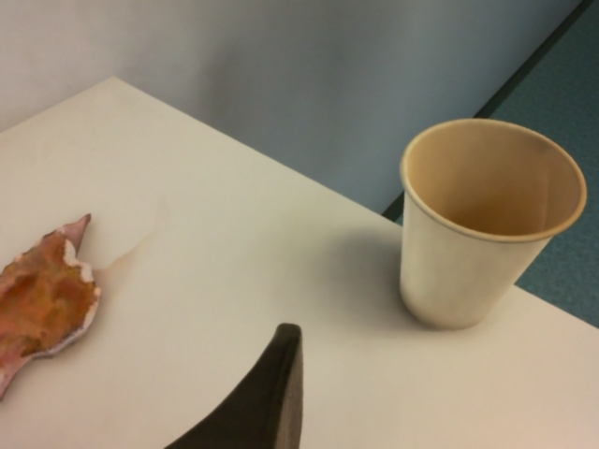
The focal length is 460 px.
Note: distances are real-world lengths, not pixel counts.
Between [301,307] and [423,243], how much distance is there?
0.084 metres

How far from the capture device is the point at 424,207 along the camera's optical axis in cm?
17.8

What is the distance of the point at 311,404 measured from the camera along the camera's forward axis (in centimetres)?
21.7

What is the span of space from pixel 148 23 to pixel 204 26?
0.069 meters

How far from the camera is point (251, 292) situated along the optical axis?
0.854 feet

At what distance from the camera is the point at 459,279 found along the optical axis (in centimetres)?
19.9

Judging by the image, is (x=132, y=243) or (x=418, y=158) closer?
(x=418, y=158)

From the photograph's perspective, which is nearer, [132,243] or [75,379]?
[75,379]

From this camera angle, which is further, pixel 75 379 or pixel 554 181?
pixel 75 379

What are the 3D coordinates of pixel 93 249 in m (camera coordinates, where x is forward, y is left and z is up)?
(0.284, 0.127, -0.015)

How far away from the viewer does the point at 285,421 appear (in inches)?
3.36

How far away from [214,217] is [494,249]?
17.9cm

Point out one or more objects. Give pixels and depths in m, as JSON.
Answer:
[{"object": "ragged reddish-brown scrap", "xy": [32, 319], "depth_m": 0.229}, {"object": "paper cup", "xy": [455, 249], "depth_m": 0.184}]

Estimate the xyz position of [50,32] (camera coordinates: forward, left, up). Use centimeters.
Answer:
(36.3, 19.5, 15.1)

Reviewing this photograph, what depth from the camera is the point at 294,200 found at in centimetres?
30.8

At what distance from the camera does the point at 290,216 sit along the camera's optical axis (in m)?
0.299

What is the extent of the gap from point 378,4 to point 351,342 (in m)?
0.642

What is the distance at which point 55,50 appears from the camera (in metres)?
0.372
